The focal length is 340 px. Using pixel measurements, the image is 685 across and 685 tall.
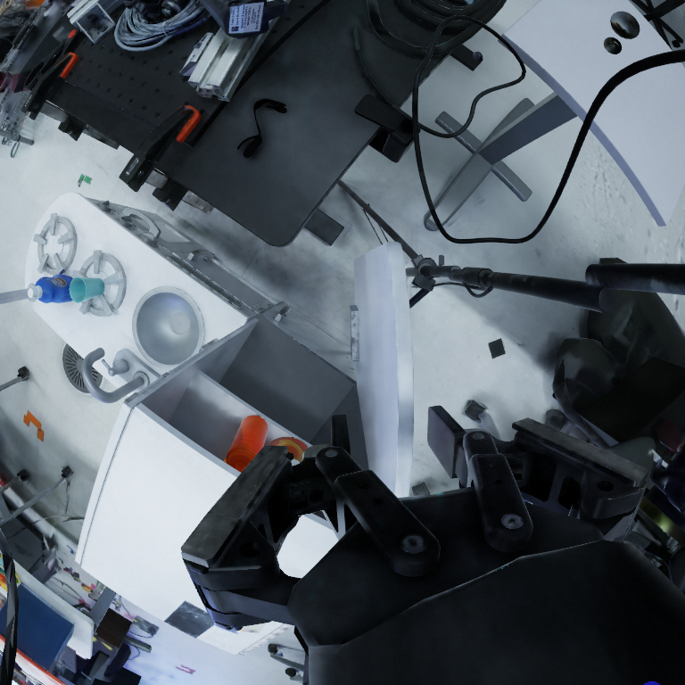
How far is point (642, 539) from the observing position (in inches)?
28.54

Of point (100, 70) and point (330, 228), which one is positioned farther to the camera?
point (330, 228)

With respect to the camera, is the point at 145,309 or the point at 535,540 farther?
the point at 145,309

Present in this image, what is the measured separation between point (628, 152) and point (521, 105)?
28.97 inches

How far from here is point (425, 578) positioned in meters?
0.062

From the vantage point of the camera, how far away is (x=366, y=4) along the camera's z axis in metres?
0.269

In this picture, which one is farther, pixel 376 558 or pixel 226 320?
pixel 226 320

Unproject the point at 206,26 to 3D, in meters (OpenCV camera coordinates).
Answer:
(-0.161, -0.374, 0.260)

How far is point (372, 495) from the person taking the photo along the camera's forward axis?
0.087 meters

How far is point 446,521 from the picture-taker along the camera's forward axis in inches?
3.19

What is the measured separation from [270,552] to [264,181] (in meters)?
0.332

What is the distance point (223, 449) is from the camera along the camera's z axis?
42.0cm

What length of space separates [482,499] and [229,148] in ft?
1.213

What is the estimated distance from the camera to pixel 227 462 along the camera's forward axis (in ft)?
1.067

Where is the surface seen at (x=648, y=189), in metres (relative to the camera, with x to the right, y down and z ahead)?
(0.509, -0.254, 0.367)

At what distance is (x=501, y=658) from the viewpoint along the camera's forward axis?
2.4cm

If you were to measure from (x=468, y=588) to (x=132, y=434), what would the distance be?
0.281 m

